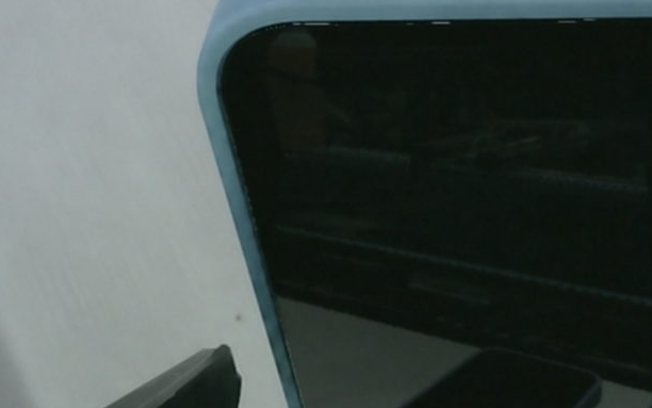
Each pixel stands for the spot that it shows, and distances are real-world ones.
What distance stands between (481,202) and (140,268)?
206 millimetres

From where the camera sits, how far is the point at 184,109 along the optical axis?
30.6 centimetres

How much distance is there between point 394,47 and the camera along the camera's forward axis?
9.5 cm

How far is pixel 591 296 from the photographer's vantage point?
125 millimetres

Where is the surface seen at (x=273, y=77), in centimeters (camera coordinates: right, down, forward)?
(-0.7, -1.6, 10.1)

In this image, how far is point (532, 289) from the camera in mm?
126

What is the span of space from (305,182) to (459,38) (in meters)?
0.033

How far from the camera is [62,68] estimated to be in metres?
0.315

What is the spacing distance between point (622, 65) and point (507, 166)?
0.021 m

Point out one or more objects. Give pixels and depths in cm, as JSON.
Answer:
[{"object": "phone", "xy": [411, 142], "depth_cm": 10.6}]

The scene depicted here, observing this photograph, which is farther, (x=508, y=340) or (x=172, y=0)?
(x=172, y=0)

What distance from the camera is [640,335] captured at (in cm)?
13.1

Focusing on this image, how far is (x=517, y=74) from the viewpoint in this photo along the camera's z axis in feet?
0.314

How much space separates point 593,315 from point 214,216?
18.9 centimetres

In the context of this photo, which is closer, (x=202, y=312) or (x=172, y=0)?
(x=202, y=312)

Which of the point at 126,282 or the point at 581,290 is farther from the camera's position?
the point at 126,282

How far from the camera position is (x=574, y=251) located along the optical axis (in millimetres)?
118

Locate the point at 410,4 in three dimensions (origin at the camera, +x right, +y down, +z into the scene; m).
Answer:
(0.010, -0.023, 0.090)
